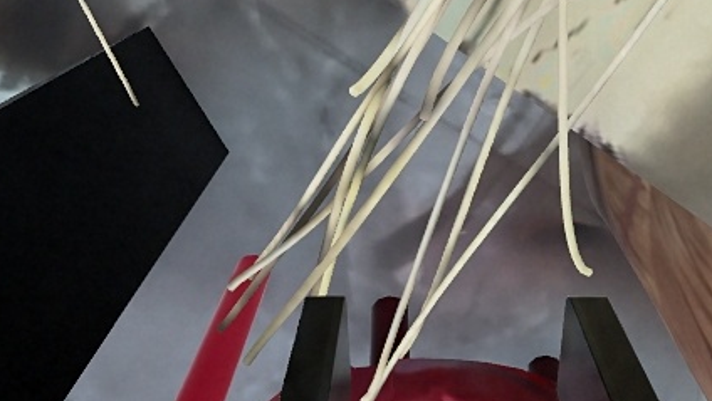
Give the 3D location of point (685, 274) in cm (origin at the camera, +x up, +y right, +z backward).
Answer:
(-4.4, 19.8, -37.4)

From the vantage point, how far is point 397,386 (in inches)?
21.03

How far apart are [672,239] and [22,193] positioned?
14.92 inches

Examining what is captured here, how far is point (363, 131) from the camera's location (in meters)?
0.15

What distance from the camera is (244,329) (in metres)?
0.58

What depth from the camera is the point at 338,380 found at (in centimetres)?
10.1

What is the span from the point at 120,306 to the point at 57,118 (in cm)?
12.2

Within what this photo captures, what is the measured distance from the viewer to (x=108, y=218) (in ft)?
1.38

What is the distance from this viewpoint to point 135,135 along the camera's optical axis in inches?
19.07

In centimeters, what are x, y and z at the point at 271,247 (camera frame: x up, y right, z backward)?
(-1.2, -2.2, -17.6)

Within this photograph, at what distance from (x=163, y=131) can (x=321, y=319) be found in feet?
1.47

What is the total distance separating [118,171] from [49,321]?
0.13 metres

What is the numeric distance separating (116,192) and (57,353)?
127 mm

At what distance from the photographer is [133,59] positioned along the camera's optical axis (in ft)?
1.72

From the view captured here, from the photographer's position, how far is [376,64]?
14.6cm

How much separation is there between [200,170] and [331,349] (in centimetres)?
47.5

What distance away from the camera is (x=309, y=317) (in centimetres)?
10.5

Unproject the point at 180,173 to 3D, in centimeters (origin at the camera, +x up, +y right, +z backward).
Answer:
(2.2, -13.6, -52.2)
